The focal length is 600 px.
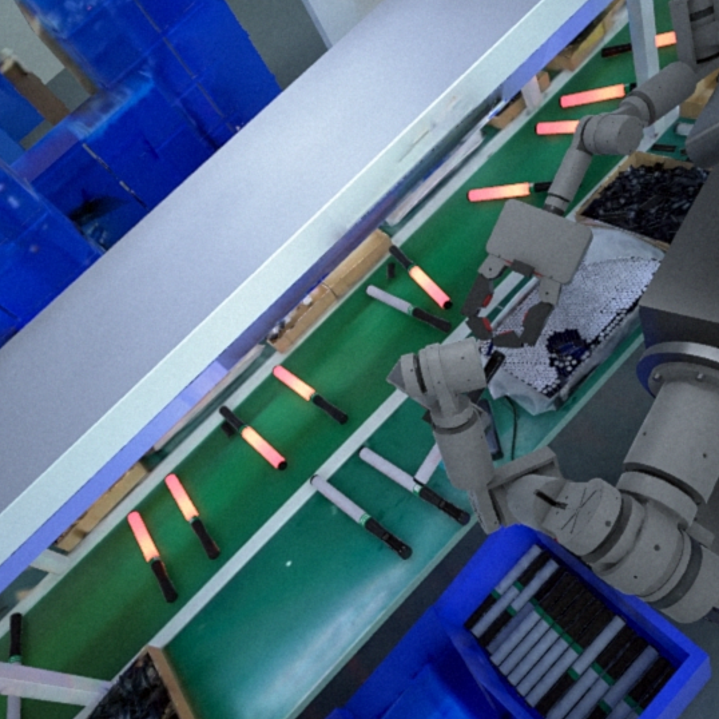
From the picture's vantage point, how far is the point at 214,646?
1.36 metres

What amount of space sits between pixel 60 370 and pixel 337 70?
35.58 inches

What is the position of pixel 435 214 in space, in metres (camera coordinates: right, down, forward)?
(0.234, -0.447, 1.830)

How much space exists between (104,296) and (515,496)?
0.96 metres

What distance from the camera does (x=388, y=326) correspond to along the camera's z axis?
5.447 feet

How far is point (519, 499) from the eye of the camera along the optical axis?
79.9cm

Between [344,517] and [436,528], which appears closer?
[436,528]

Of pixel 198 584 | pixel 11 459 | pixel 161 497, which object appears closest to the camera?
pixel 11 459

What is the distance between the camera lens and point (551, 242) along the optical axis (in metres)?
1.12

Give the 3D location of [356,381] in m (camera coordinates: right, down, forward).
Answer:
(-0.008, 0.059, 1.604)

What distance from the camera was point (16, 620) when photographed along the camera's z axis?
1.67 metres

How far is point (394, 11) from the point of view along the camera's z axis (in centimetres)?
142.8

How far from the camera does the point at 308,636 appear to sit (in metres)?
1.27

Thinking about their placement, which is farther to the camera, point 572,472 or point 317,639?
point 572,472

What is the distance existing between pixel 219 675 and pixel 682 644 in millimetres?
1036

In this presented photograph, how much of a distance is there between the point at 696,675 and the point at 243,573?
3.513ft

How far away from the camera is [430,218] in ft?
6.00

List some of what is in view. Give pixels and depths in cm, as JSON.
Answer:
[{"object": "lit wand", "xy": [245, 432], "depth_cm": 165.0}, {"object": "battery container", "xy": [543, 402], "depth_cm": 126.1}]
